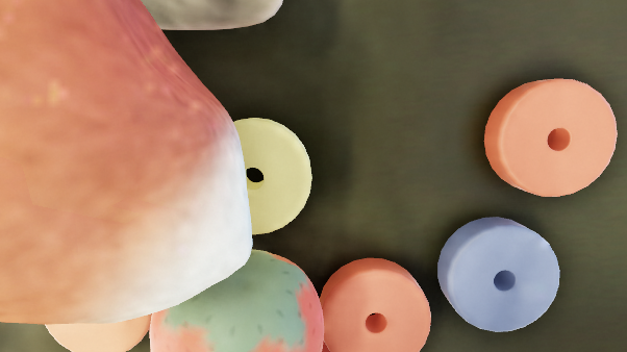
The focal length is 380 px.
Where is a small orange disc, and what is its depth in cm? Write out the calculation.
Pixel: (560, 134)
Edges: (550, 79), (550, 196)
Size in the image = 196 - 79 = 117 px
Real size ≈ 3.7 cm
Depth = focal length * real size / size in the image = 380 * 3.7 / 117 = 12.0 cm
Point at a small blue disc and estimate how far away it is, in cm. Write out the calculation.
Pixel: (504, 287)
Edges: (455, 231), (540, 315)
Size in the image = sqrt((540 - 455)^2 + (315 - 231)^2) = 120 px
Real size ≈ 3.8 cm
Depth = focal length * real size / size in the image = 380 * 3.8 / 120 = 12.0 cm
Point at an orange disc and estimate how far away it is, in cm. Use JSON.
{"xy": [392, 282], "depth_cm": 12.3}
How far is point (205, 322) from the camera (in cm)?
9.2
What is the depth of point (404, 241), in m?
0.133
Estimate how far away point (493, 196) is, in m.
0.131
